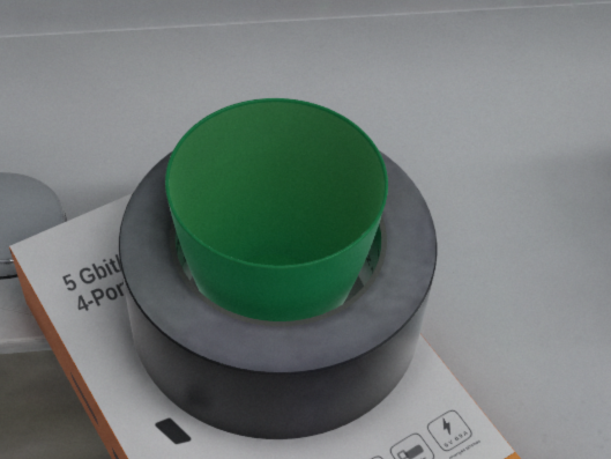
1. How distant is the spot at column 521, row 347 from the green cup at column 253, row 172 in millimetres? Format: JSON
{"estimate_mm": 151}
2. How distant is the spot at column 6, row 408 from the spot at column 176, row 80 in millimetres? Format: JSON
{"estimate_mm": 193}
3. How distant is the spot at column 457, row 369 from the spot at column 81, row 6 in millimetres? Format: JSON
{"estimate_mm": 287}
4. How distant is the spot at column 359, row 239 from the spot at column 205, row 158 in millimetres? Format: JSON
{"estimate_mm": 76}
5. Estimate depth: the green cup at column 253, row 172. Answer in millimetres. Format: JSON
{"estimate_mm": 405}
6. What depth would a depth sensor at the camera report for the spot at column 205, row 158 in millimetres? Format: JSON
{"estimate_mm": 385}
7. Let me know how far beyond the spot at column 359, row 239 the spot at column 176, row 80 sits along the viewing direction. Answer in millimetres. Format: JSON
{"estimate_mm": 216}
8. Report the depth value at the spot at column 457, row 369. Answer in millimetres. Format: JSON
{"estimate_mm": 455}
